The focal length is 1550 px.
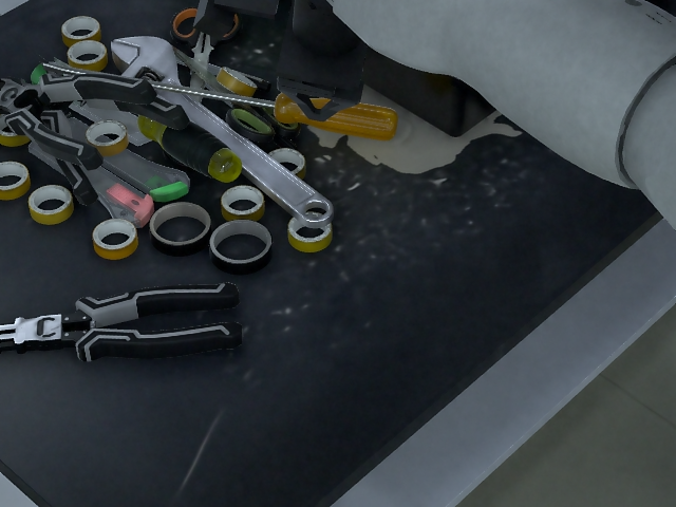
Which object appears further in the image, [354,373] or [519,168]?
[519,168]

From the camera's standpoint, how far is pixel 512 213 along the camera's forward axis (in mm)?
1268

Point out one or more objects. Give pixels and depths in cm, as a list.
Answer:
- orange handled screwdriver [371,126]: 131.2 cm
- green handled scissors [271,124]: 131.9 cm
- small tape roll [94,66]: 139.2 cm

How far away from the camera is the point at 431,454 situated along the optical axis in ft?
5.28

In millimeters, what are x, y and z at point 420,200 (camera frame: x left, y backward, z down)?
(-68, -1280, -44)

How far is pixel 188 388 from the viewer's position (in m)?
1.14

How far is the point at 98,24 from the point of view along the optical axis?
142.9 centimetres

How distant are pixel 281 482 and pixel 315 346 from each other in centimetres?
12.7

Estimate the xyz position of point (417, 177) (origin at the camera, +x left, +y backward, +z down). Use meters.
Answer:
(-0.067, -1.299, -0.063)

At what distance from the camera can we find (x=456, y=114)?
131.1 cm

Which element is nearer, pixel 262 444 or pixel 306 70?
pixel 262 444

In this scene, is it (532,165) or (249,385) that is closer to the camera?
(249,385)

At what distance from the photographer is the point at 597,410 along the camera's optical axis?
6.759 ft

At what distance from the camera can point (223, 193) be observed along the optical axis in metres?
1.27

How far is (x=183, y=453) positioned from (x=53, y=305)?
7.10 inches

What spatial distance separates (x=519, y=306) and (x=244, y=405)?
0.752 feet

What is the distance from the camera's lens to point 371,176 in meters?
1.30

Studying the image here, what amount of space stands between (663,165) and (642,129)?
3.3cm
